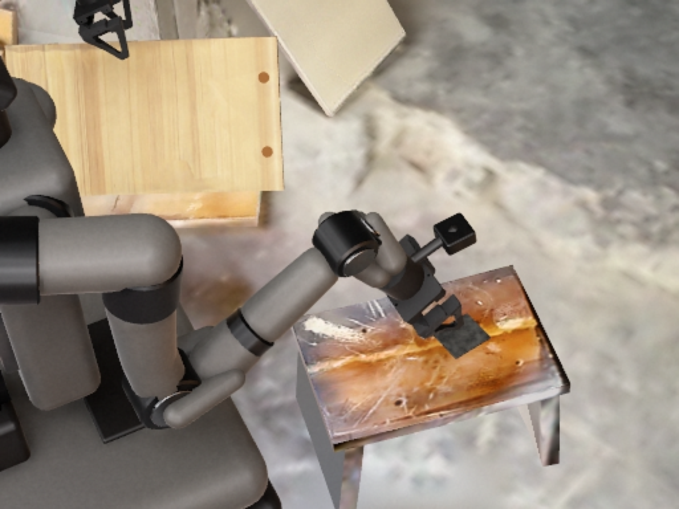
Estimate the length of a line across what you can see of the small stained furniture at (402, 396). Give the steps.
Real span ≈ 38.4 cm
Opposite edges: (305, 420), (558, 358)
Span in the image = √((558 - 305)² + (420 - 358)²) = 260 px
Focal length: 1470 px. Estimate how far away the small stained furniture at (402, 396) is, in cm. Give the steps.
Depth = focal length · real span / span in the image = 1470 · 38.4 / 260 = 217.1 cm
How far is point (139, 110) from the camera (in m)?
2.44
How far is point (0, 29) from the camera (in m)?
2.52
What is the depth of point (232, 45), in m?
2.41
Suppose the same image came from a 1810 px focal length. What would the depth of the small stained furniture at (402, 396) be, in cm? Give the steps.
Depth = focal length · real span / span in the image = 1810 · 38.4 / 260 = 267.3 cm
